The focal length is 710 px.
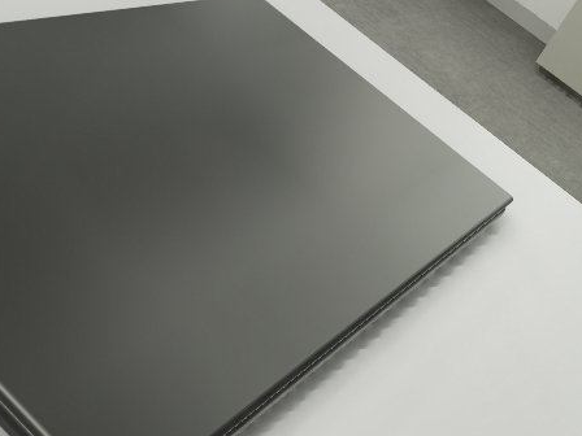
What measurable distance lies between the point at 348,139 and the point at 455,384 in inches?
6.23

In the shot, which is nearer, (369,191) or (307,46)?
(369,191)

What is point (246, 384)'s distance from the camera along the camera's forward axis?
25.6 centimetres

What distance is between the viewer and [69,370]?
0.236m

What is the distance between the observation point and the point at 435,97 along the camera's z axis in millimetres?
549

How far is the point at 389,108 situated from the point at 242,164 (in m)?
0.144

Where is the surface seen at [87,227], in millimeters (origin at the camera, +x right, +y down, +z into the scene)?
(-79, 4, 286)

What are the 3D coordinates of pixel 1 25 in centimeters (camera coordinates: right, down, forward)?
(-13.8, -9.2, 36.6)

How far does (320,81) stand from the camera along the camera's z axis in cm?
45.2

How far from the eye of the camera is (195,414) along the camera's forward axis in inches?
9.43

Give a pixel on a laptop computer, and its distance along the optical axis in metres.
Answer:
[8,179], 0.290 metres

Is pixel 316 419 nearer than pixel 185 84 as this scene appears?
Yes

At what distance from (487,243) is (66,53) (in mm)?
254

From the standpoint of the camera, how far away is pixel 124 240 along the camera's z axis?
28.8 centimetres

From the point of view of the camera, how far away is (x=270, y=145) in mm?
377

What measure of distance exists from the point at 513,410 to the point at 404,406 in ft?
0.202

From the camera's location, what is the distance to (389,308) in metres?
0.338
